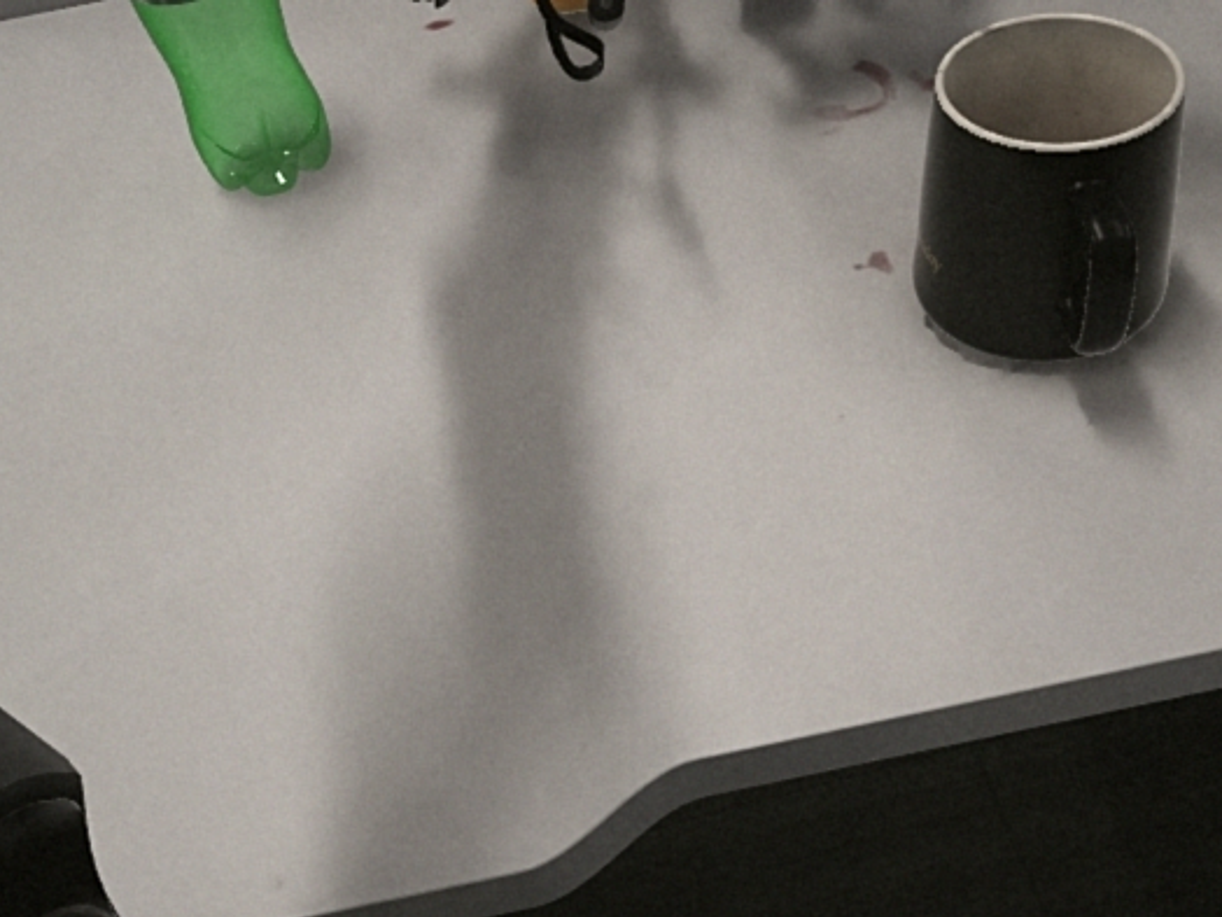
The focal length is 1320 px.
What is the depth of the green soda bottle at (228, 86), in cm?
59.1
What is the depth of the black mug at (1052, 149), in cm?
46.9
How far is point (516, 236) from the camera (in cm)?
58.3
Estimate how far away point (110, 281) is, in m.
0.598
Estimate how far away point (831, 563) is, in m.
0.446
